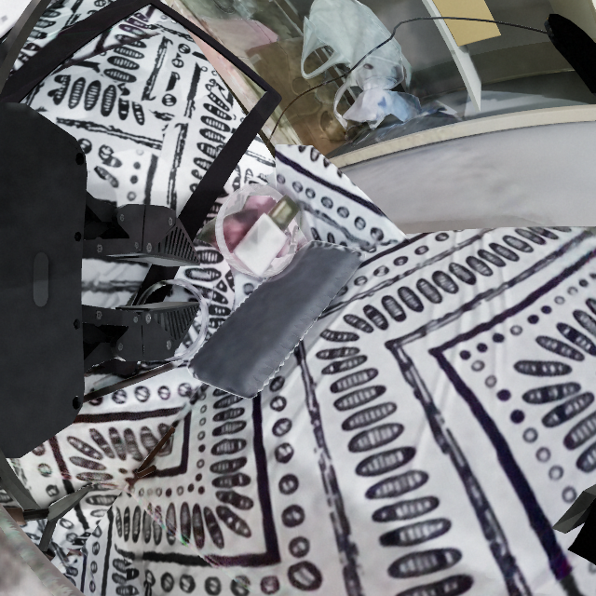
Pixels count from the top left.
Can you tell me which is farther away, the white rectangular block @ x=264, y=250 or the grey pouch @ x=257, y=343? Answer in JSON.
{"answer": "white rectangular block"}
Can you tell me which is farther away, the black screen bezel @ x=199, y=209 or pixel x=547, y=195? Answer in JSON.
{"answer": "pixel x=547, y=195"}
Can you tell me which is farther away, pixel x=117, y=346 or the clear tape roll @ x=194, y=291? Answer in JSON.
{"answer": "clear tape roll @ x=194, y=291"}
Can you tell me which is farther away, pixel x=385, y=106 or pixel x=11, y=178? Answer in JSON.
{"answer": "pixel x=385, y=106"}
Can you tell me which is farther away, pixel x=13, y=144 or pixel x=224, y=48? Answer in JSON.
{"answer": "pixel x=224, y=48"}
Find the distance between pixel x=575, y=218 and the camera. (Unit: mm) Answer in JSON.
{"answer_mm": 247}
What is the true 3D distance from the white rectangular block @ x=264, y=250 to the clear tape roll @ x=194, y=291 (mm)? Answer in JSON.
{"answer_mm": 74}
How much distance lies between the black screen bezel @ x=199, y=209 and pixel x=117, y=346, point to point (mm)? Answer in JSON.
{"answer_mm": 162}
